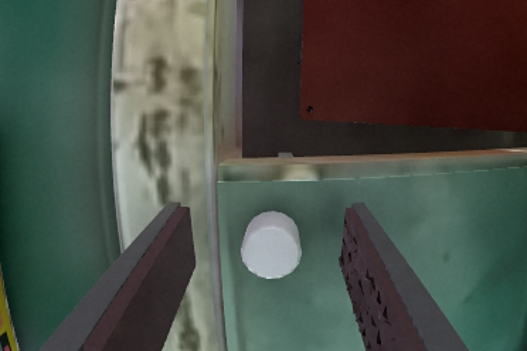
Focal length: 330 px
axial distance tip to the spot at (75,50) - 34 mm.
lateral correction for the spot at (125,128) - Left.
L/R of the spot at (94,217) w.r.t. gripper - Left.
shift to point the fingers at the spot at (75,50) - Left by 77 mm; up by 57 mm.
